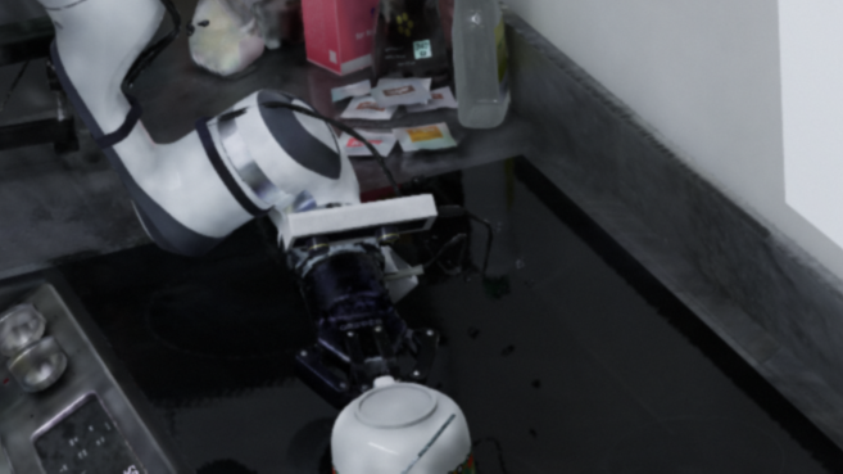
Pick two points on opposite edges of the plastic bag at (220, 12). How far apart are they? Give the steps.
Actual size ≈ 7.0 cm
Edges: (195, 9), (255, 18)
Size in pixels = sqrt((255 - 195)^2 + (18 - 9)^2) = 61 px
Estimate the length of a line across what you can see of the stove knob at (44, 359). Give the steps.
Actual size ≈ 5.3 cm
Edges: (16, 381), (62, 346)
Size in pixels = sqrt((62 - 16)^2 + (381 - 346)^2) = 58 px
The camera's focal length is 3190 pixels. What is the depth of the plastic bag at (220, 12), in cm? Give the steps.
Depth = focal length * actual size / size in pixels = 3190 * 7.0 / 61 = 366.1 cm
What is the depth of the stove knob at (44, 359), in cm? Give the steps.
Depth = focal length * actual size / size in pixels = 3190 * 5.3 / 58 = 291.5 cm
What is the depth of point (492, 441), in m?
2.798
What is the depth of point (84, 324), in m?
3.068
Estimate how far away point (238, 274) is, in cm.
313.9
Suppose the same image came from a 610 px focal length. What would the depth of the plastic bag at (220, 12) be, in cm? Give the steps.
Depth = focal length * actual size / size in pixels = 610 * 7.0 / 61 = 70.0 cm
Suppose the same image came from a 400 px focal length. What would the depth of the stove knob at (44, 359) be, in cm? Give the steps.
Depth = focal length * actual size / size in pixels = 400 * 5.3 / 58 = 36.6 cm
